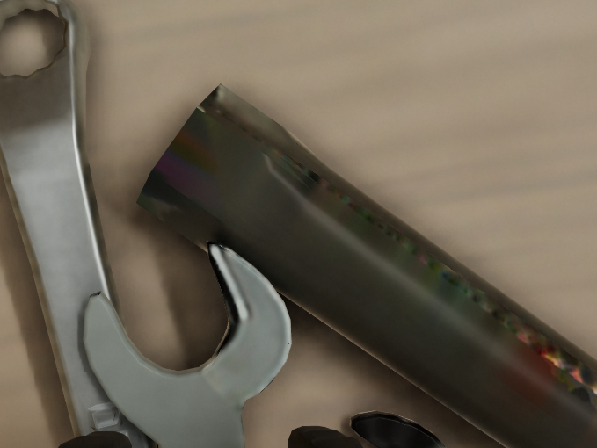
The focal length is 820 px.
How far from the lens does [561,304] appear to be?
0.521 feet

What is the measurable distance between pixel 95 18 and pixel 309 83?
0.042 metres

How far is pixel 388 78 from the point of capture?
0.507ft

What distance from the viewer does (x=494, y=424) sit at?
140mm

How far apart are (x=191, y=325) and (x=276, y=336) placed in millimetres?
24

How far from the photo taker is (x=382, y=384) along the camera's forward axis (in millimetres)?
157

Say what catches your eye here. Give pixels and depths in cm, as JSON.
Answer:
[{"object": "grey long tube spanner", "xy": [516, 373], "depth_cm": 13.6}, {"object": "open end wrench", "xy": [252, 344], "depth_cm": 13.5}]

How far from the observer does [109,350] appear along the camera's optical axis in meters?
0.132

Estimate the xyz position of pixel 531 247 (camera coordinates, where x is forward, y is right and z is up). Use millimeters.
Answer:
(158, 43, -4)

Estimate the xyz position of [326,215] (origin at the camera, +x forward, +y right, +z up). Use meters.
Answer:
(0.132, 0.004, 0.001)

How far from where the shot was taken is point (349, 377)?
0.512 ft

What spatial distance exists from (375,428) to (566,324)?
1.62 inches

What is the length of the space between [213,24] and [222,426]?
0.073 metres

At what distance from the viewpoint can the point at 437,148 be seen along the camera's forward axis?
0.156m

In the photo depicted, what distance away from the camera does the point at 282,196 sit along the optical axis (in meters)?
0.131
